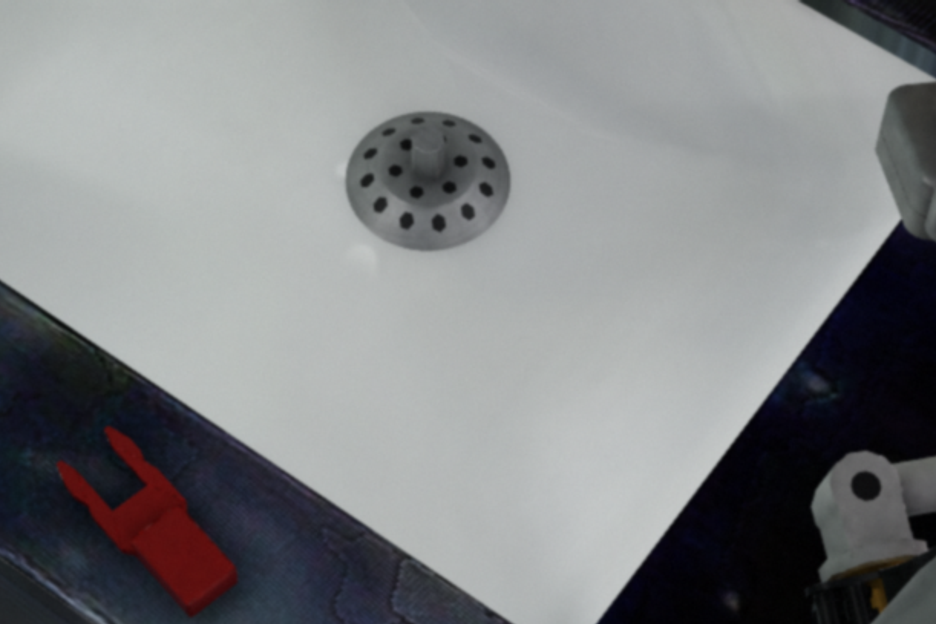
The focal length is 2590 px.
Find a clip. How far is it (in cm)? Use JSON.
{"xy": [172, 552], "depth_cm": 90.6}
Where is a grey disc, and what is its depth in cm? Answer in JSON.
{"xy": [452, 192], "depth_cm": 116.6}
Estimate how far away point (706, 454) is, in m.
1.030
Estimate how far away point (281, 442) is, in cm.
110.9
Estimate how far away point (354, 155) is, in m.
1.187
